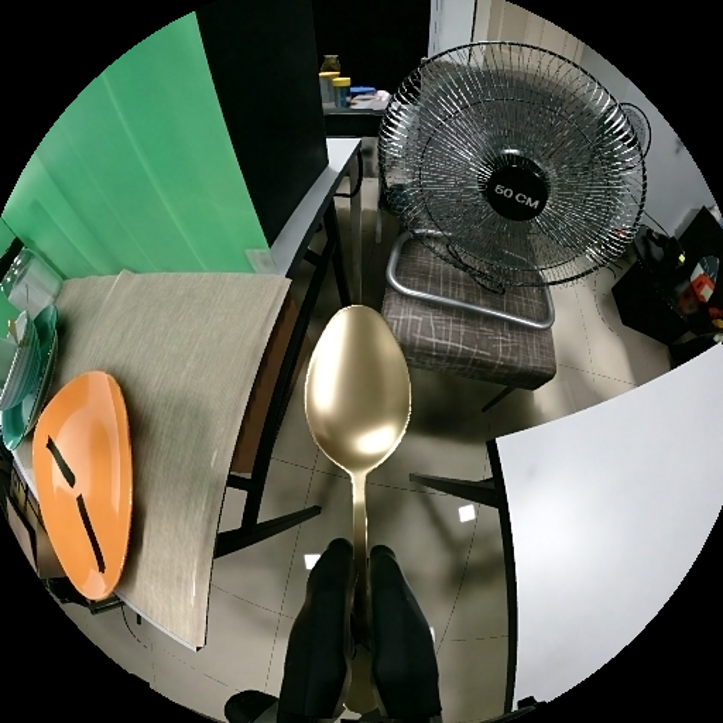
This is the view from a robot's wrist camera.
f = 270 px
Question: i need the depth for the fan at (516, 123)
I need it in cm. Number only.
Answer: 24.5

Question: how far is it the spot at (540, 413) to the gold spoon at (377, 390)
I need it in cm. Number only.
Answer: 108.2

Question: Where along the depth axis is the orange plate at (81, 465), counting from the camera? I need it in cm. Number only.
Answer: 15.1

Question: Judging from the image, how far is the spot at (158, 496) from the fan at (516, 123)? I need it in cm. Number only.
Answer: 62.8

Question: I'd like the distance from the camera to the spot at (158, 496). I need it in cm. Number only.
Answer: 15.3

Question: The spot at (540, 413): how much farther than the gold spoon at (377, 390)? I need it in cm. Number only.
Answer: 78.8

